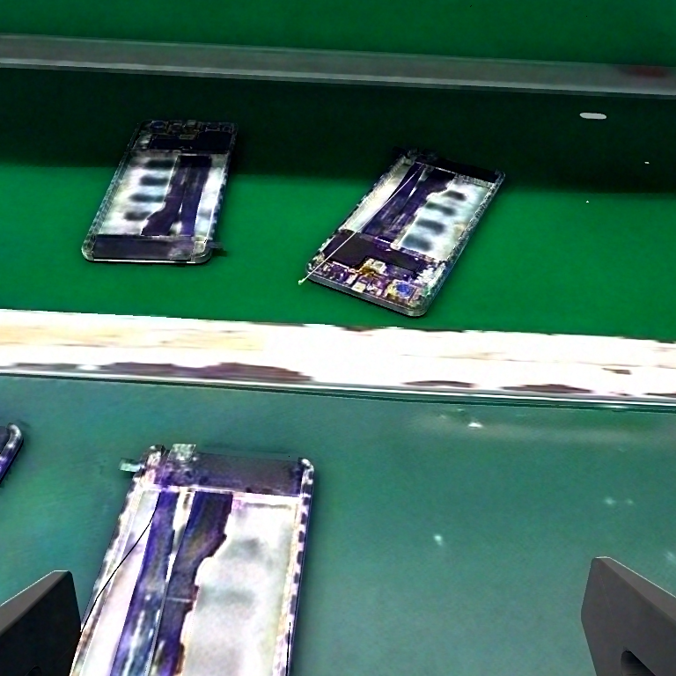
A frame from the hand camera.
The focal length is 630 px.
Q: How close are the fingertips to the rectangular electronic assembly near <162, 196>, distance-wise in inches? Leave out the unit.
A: 13.9
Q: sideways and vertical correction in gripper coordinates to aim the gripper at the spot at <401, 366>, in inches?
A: right by 1.4, down by 2.0
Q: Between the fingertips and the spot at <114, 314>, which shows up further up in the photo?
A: the spot at <114, 314>
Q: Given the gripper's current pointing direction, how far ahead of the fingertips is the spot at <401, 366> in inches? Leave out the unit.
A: 8.0
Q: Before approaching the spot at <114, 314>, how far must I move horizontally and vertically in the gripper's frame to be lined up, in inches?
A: left by 4.6, down by 1.4
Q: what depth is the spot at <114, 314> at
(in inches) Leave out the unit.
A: 13.6
